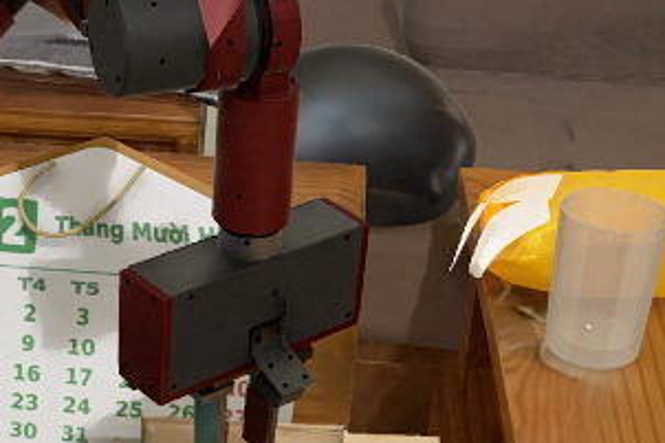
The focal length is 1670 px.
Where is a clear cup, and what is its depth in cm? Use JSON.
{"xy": [597, 285], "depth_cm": 115.8}
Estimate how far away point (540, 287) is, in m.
1.297
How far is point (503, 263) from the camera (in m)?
1.267
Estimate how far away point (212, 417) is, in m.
1.038
